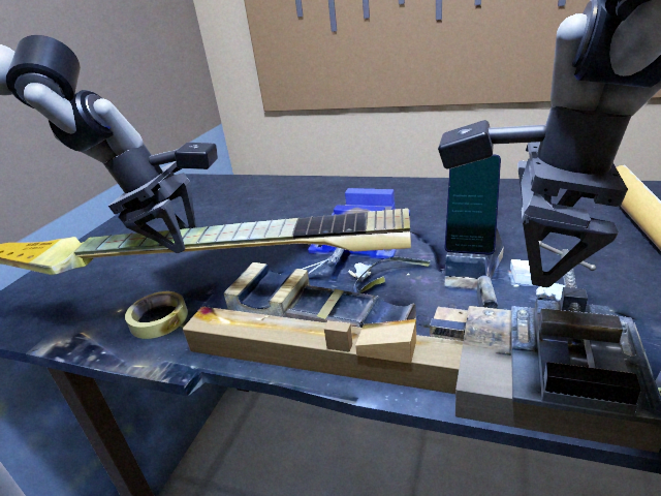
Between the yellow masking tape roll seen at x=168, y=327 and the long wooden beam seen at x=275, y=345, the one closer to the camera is the long wooden beam.
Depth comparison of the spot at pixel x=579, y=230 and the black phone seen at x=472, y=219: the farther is the black phone seen at x=472, y=219.
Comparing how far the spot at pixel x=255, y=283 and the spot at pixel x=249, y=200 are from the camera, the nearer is the spot at pixel x=255, y=283.
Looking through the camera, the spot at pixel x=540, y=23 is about 44.3 inches away.
